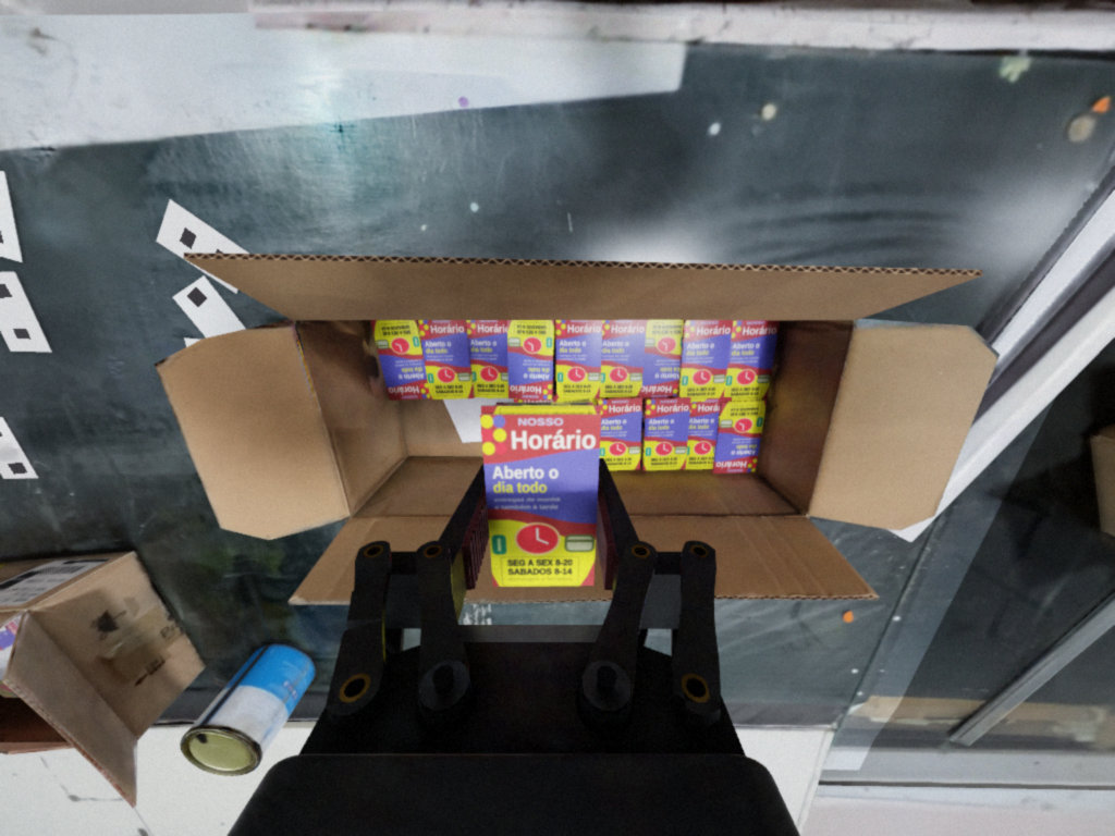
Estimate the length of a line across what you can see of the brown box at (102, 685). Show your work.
Actual size ≈ 27.7 cm
Edges: (102, 552), (102, 776)
Size in pixels = 776 - 552 = 224 px
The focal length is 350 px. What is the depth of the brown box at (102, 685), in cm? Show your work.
Distance = focal length × actual size / size in pixels = 350 × 27.7 / 224 = 43.3 cm
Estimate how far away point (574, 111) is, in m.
0.34
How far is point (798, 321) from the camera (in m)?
0.34
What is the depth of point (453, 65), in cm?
33.4
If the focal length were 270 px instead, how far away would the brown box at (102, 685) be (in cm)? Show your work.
Distance = focal length × actual size / size in pixels = 270 × 27.7 / 224 = 33.4 cm
